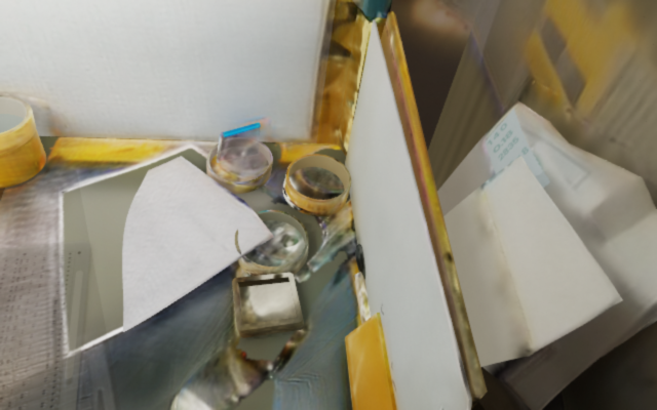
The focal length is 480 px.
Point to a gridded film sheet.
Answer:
[104,396]

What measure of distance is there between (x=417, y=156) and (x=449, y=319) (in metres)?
0.144

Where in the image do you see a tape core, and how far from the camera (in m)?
(255, 186), 0.602 m

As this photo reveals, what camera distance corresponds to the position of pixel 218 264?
0.509m

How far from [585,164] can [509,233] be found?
73 millimetres

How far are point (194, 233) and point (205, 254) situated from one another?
0.034m

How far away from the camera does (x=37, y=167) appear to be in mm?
580

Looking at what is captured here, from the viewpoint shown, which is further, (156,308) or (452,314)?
(156,308)

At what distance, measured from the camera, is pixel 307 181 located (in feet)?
2.029

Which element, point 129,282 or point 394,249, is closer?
point 394,249

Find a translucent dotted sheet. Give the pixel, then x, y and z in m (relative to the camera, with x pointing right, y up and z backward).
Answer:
[75, 305], at (-0.249, -0.099, -0.475)

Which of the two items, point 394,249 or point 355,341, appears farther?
point 355,341

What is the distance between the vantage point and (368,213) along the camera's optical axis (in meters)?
0.516

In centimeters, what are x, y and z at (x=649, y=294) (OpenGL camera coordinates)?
(19.9, -5.6, -30.0)

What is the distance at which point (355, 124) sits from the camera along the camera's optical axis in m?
0.590

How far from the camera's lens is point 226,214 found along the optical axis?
1.811 ft

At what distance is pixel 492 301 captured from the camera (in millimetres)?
357

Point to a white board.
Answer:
[430,288]

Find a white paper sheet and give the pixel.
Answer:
[205, 221]

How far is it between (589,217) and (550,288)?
2.52 inches

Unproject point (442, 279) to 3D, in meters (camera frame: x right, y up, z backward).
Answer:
(0.076, -0.049, -0.322)

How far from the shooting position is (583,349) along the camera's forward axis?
0.331m
